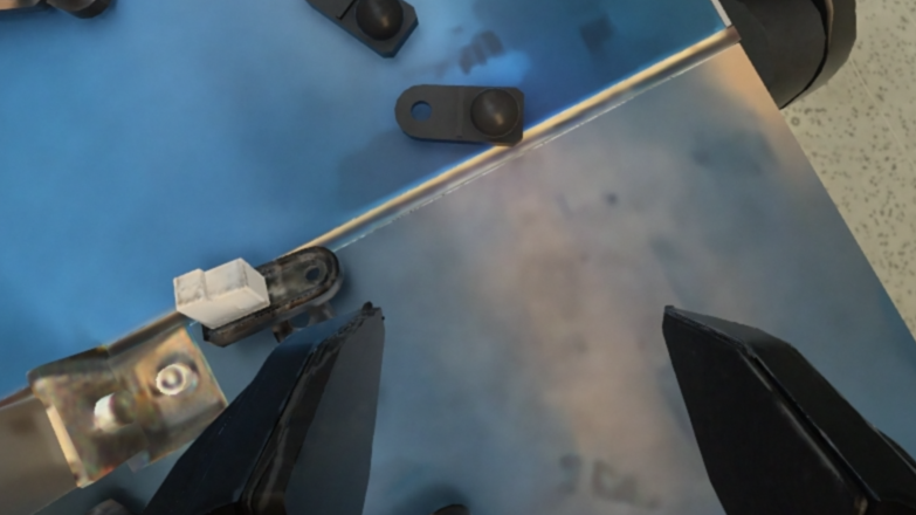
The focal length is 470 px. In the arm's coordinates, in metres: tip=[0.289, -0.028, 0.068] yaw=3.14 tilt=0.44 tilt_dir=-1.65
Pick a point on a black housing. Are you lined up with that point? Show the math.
Black housing: at (489, 124)
Spot straight below the gripper: (500, 289)
Error right in the picture: about -0.004 m
Error up in the picture: about 0.054 m
Picture right, in the arm's axes = (cos(yaw), sin(yaw)) = (cos(3.14), sin(3.14)) = (-1.000, 0.002)
Picture up, in the arm's axes = (-sin(yaw), cos(yaw)) = (-0.002, -1.000)
Move = error right * picture right + error up * picture up = -0.004 * (-1.000, 0.002) + 0.054 * (-0.002, -1.000) = (0.004, -0.054) m
Target = tip + move = (0.289, -0.028) + (0.004, -0.054) = (0.293, -0.082) m
Length of the move = sqrt(0.004^2 + (-0.054)^2) = 0.054 m
Lined up (within 0.02 m)? 0.054 >= 0.02, so no
